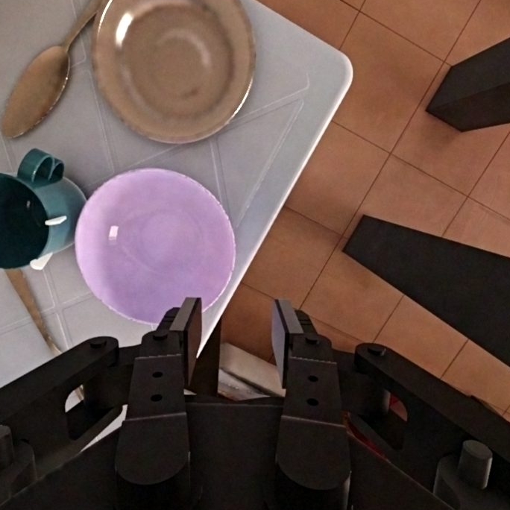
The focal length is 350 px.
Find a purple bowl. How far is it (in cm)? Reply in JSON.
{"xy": [120, 238], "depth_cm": 37.8}
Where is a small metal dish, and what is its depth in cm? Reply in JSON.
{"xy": [164, 46], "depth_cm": 34.2}
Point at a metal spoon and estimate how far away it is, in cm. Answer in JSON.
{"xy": [37, 89], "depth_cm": 35.5}
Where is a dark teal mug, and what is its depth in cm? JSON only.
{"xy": [4, 222], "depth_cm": 34.9}
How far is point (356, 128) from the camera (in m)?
1.09
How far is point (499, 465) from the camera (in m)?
0.07
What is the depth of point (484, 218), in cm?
115.2
